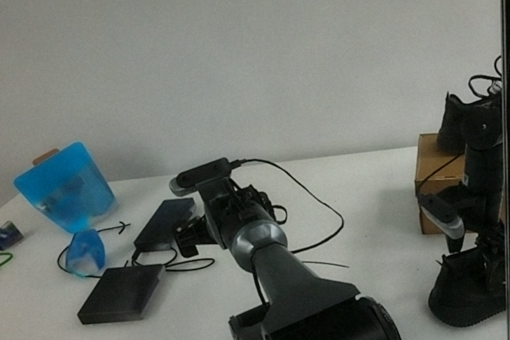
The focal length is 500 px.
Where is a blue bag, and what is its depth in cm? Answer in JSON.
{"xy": [54, 184], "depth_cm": 126.3}
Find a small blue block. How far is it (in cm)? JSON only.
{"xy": [88, 249], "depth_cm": 112.0}
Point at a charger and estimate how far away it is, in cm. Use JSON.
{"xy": [114, 301], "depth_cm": 97.4}
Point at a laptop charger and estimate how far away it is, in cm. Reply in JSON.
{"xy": [183, 209], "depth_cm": 125.2}
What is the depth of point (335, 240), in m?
1.05
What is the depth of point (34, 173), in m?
1.25
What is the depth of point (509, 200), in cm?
41.2
